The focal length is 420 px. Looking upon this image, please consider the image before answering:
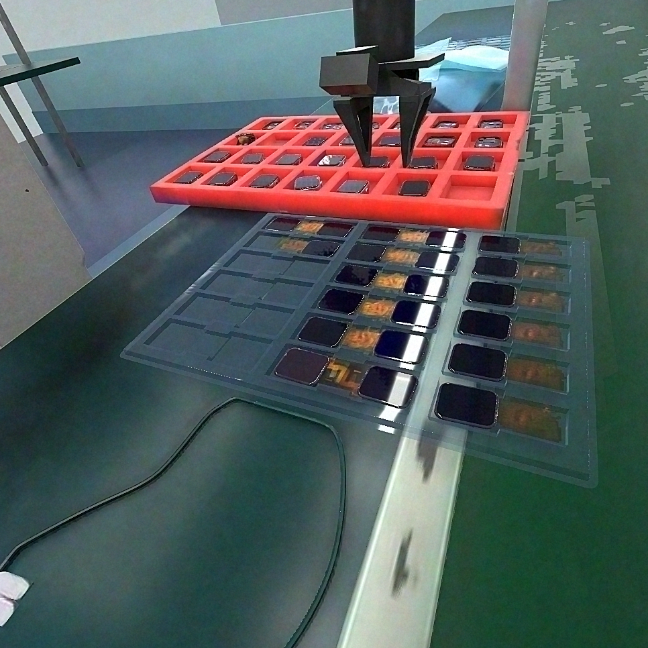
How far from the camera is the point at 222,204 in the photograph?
60.0cm

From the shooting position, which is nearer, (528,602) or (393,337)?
(528,602)

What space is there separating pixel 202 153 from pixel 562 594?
0.750 metres

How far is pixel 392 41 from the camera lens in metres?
0.370

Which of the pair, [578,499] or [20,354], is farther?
[20,354]

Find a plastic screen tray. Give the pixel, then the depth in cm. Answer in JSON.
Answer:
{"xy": [279, 300], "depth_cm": 41.3}

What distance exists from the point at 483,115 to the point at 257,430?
63.9 cm

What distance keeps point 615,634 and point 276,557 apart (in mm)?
167

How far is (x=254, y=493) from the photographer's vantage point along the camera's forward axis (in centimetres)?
26.7

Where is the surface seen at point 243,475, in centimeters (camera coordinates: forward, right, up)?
(27.8, -5.3, -10.0)

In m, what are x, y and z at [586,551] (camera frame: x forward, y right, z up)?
(0.217, 0.137, -0.119)

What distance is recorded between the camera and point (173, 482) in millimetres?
281

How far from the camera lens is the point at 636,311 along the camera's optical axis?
0.338 meters

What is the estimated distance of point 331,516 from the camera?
0.816ft

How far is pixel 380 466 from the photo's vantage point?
0.877 ft

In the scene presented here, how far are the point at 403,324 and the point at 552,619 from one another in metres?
0.215

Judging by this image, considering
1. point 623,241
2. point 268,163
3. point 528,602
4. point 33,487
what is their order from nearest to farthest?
1. point 528,602
2. point 33,487
3. point 623,241
4. point 268,163

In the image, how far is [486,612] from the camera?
20.4 centimetres
